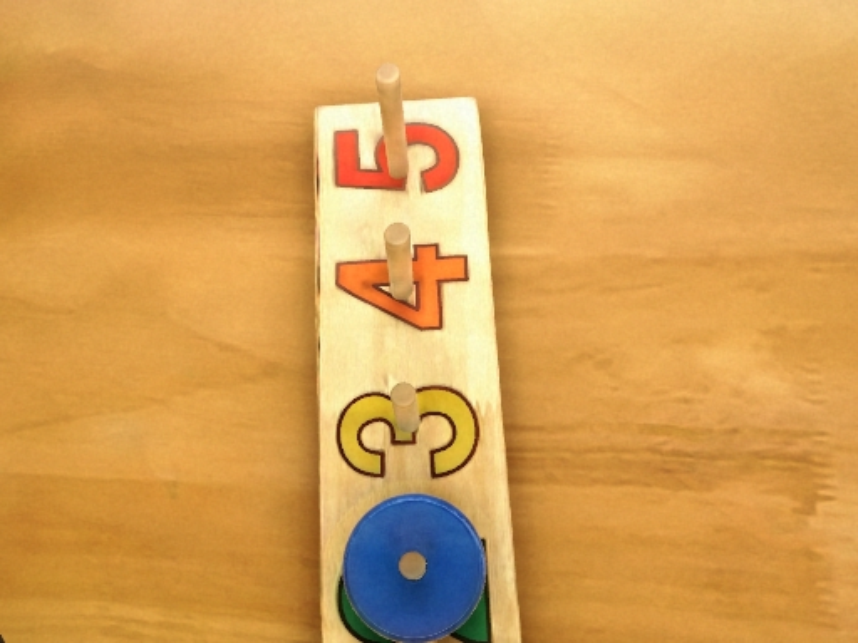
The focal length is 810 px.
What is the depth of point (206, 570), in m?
0.239
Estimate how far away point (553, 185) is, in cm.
27.3
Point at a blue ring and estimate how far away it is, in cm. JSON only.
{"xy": [438, 538], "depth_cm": 21.7}
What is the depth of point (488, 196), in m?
0.273
